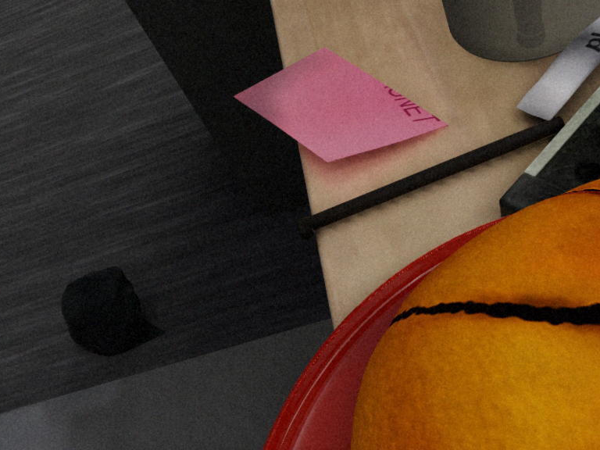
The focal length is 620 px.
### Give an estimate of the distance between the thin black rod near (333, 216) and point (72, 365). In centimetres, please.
148.7 cm

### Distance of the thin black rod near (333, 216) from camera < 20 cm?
no

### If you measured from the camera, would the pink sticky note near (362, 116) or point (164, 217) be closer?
the pink sticky note near (362, 116)

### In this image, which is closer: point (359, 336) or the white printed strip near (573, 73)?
point (359, 336)

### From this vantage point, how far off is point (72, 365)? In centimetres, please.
160.0 cm

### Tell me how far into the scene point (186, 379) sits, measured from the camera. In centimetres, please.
145.8 cm

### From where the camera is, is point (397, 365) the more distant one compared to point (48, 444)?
no

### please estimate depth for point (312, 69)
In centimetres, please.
35.9 cm

